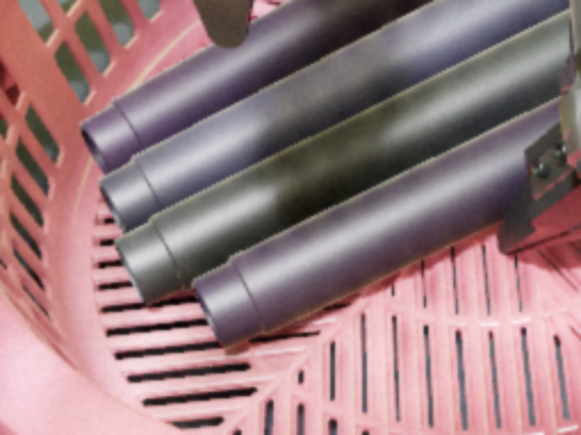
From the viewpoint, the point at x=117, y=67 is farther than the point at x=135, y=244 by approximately 67mm.
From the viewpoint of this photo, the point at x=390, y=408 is 424mm away.
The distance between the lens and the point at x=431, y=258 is 453mm.
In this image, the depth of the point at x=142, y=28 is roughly 521mm.
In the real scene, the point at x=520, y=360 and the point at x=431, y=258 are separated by 42mm, point to point.
